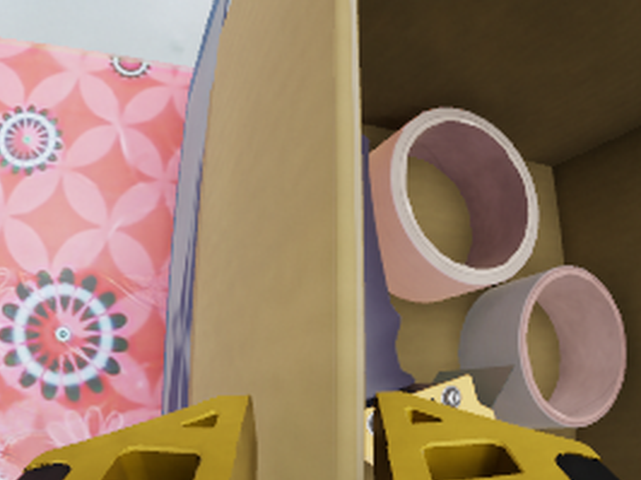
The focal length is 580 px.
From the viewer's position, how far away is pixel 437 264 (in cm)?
25.3

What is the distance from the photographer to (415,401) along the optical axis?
0.09m

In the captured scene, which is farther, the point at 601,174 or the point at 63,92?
the point at 63,92

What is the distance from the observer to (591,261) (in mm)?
334

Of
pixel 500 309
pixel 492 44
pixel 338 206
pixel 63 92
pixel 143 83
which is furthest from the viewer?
pixel 143 83

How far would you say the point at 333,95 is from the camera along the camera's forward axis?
8.0cm

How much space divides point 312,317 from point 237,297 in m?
0.05

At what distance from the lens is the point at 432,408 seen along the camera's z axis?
81 millimetres

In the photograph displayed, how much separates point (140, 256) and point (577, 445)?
432mm

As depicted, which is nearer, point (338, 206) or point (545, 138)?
point (338, 206)

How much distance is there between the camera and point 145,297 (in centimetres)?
45.2

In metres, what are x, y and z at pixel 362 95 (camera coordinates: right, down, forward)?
(0.021, -0.073, 0.285)

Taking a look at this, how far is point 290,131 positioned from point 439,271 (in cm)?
16.7

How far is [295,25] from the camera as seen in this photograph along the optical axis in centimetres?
10.6

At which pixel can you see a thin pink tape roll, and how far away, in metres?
(485, 331), 0.288 metres

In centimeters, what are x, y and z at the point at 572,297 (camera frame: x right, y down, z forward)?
(14.5, 3.5, 31.3)

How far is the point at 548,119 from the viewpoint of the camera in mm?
306

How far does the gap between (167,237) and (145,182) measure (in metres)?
0.05
